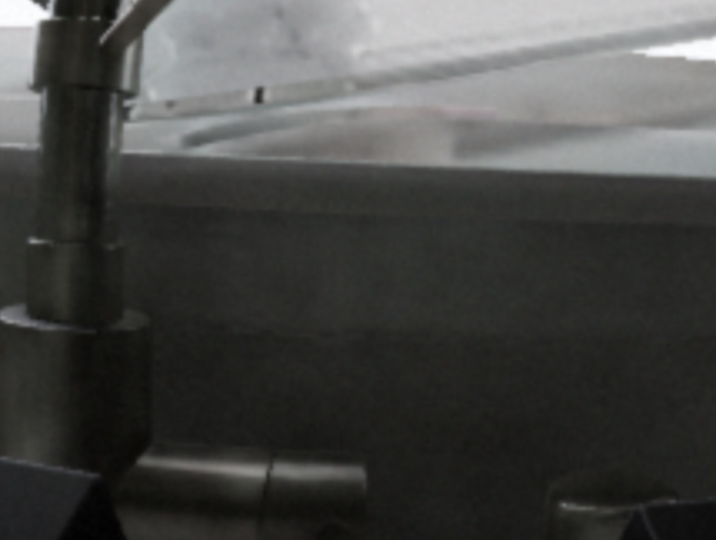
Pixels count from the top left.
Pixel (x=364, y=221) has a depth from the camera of 28.5 centimetres.
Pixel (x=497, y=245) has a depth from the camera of 28.6 centimetres.
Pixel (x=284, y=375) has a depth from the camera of 28.8 centimetres.
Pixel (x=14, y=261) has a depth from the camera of 28.5 centimetres.
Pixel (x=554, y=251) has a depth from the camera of 28.6 centimetres.
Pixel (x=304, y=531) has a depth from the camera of 20.4 centimetres.
